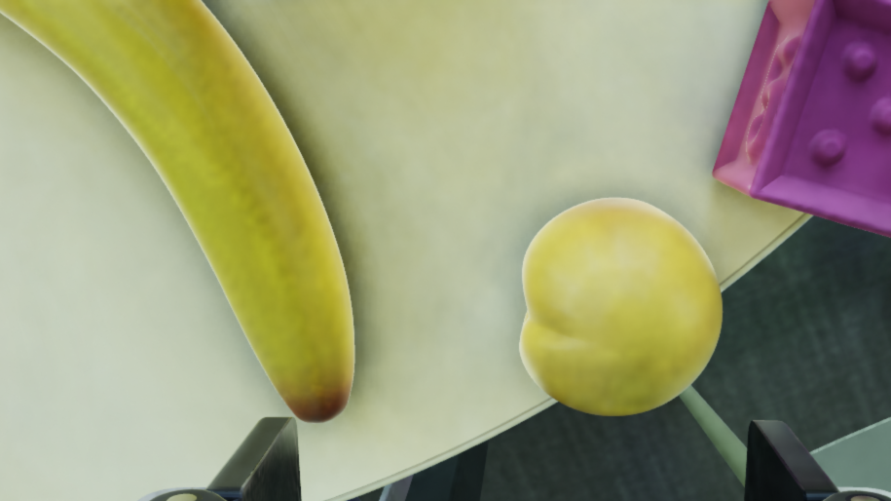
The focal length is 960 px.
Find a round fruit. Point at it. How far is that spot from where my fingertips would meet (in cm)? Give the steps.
Where the fingertips would meet: at (519, 443), depth: about 20.0 cm
Round fruit: at (619, 347), depth: about 25.1 cm
Forward = object depth - fingertip depth = 25.1 - 20.0 = 5.1 cm
Right of the fingertips: about 2.6 cm
Down from the fingertips: about -2.0 cm
Total distance = sqrt(forward^2 + right^2 + down^2) = sqrt(5.1^2 + 2.6^2 + (-2.0)^2) = 6.1 cm
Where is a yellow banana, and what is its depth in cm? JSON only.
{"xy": [279, 210], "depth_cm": 26.5}
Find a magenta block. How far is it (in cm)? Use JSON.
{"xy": [862, 110], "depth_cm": 24.2}
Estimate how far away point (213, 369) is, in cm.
31.4
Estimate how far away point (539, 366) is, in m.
0.27
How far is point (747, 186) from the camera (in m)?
0.25
